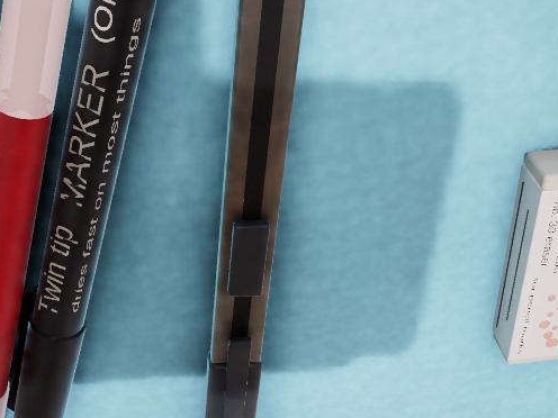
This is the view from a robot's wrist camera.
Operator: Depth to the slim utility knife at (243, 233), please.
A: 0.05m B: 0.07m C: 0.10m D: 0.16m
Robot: D
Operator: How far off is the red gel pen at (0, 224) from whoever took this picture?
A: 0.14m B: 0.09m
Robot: A
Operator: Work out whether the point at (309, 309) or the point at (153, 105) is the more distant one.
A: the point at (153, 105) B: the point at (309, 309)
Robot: B
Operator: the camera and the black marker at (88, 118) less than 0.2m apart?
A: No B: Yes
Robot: B
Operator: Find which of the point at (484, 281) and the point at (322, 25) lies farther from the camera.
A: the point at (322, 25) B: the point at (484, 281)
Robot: B
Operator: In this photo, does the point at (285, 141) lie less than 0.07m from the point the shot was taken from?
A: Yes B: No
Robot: B
